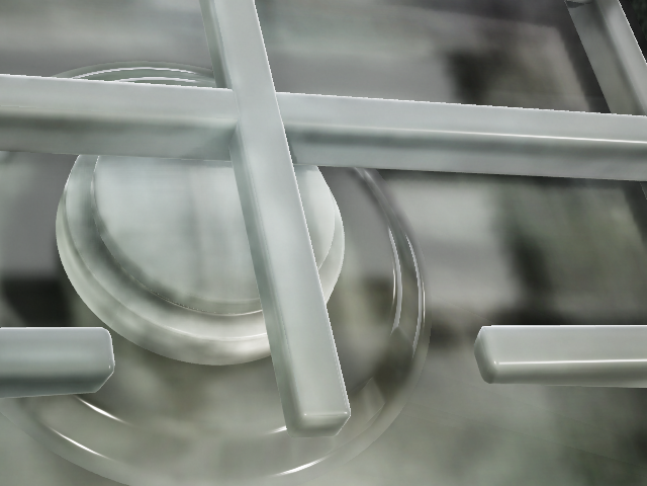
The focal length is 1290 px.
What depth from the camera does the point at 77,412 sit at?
0.280m

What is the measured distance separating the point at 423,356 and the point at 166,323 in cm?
7.2

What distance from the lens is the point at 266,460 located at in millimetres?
290

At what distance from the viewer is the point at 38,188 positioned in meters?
0.306

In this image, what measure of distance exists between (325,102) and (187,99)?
0.032m

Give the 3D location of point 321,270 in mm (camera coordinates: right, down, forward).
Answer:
(0, 7, 305)

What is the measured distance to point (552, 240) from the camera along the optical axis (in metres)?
0.360

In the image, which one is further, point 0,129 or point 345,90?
point 345,90

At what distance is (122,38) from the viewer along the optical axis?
0.352m

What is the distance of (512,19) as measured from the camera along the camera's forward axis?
0.409m

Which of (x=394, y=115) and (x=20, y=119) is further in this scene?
(x=394, y=115)

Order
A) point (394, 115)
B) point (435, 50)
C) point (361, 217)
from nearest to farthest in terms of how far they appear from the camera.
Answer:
point (394, 115)
point (361, 217)
point (435, 50)

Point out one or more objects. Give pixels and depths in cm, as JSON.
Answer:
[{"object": "stove grate", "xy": [458, 140], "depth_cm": 29.8}]

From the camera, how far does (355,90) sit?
0.369 m

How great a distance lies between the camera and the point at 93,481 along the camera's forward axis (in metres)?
0.277

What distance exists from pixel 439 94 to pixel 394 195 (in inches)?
1.73

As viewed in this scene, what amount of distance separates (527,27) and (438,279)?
110 mm

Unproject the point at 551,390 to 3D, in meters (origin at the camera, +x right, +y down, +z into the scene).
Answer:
(0.058, 0.038, 0.330)
